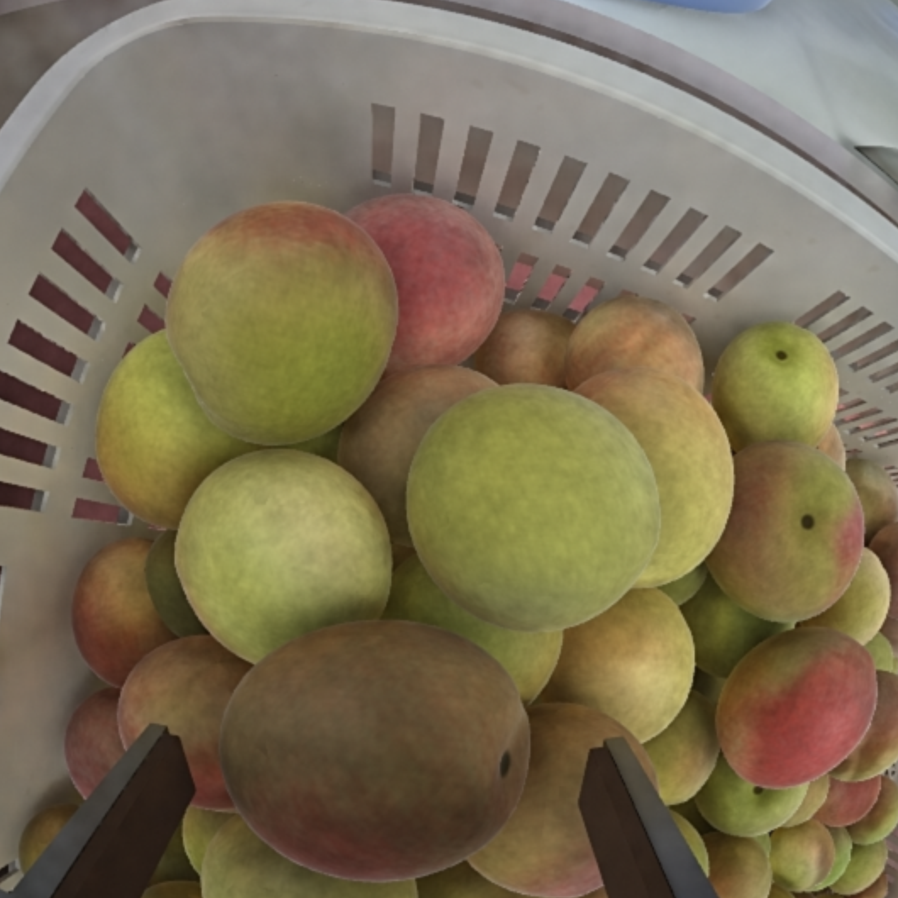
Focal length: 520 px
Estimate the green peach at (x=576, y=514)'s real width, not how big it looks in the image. 5 centimeters
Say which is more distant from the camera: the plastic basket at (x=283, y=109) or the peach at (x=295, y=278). the plastic basket
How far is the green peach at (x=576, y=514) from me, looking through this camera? 9 centimeters
